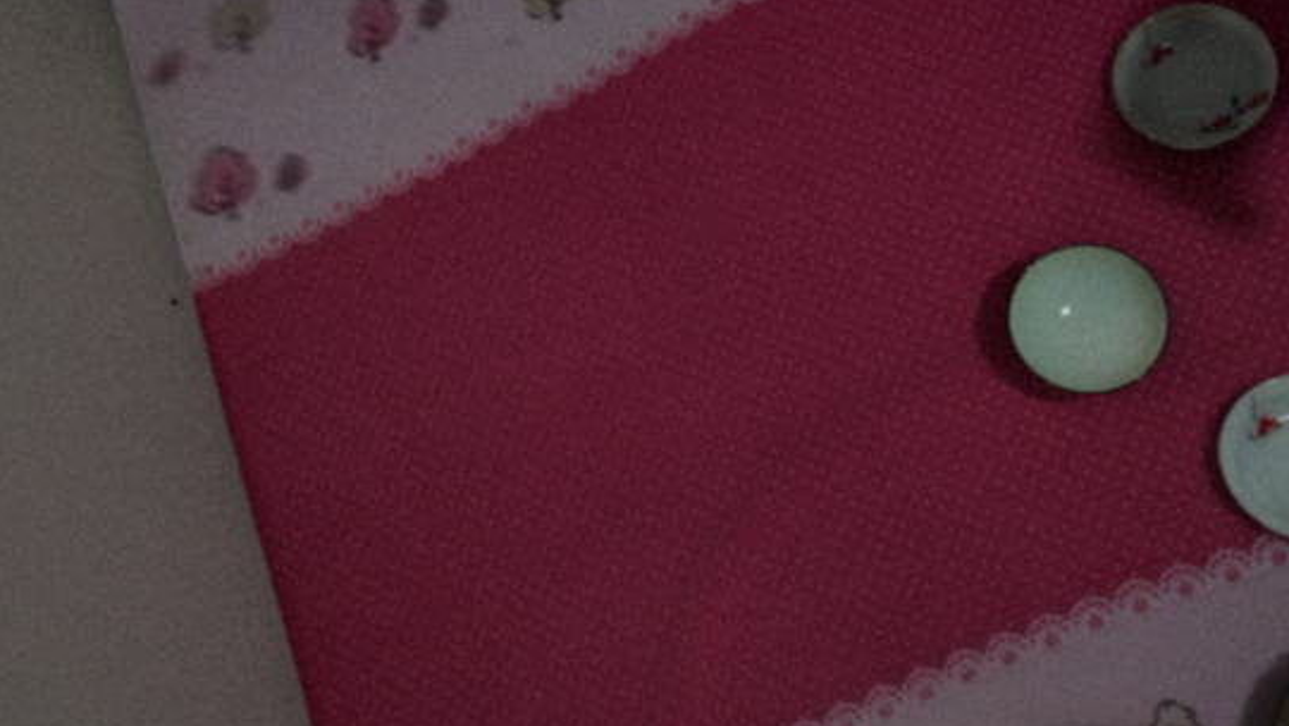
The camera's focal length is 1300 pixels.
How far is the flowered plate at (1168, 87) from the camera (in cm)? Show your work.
Actual span: about 13.7 cm
Edge pixels: (1194, 2), (1194, 148)
Apparent span = 148 - 2 = 146 px
Depth = focal length * actual span / apparent span = 1300 * 13.7 / 146 = 122.0 cm
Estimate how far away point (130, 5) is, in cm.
158.3
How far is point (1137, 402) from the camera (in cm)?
114.1
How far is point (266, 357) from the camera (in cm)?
141.9
